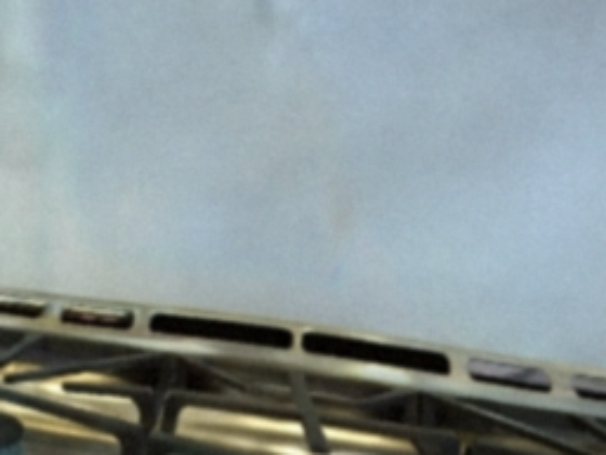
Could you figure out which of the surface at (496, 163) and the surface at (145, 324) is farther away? surface at (496, 163)
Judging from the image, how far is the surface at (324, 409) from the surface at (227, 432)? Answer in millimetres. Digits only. 92
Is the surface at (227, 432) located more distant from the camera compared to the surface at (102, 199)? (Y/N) N
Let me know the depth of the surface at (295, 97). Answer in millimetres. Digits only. 575
